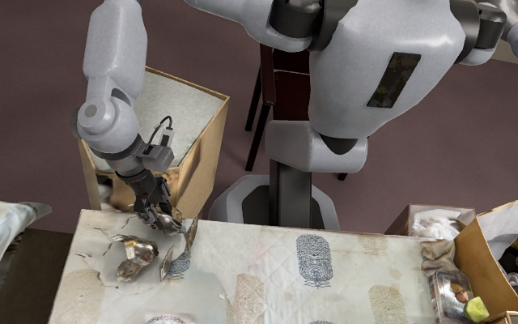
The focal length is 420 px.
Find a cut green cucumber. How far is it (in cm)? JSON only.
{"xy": [472, 308], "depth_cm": 92.3}
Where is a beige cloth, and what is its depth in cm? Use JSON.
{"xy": [440, 254], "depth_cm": 108.1}
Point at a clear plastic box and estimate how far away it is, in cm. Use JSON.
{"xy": [441, 321], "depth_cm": 95.5}
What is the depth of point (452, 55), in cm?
84.9
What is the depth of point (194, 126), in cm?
102.8
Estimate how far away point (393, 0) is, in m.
0.813
